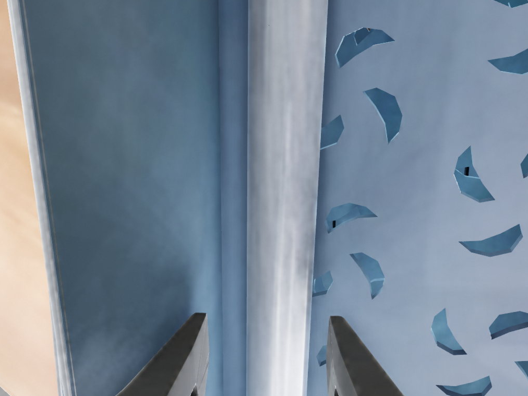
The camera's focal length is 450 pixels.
Query: Work out where to send the fingers, relative to themselves, to reach the spot at pixel (409,43). Report lengths in inches. Just the number. Positive means left and down and forward.
Result: [-1.1, -2.6, 0.6]
Query: What distance along the pointing axis separates the jaws from the spot at pixel (344,71)? Report lengths in inches. Just the number.
Result: 0.7
Query: Would lining up on the spot at pixel (456,104) mean heading right? Reply YES or NO.
Result: YES
Query: What direction, left or right, puts the gripper in line with the spot at pixel (344,71)?
Result: right
Query: how far do I still have to push forward to be even with the spot at pixel (456,104)
Report lengths in inches. Just the number.
Result: 0.4
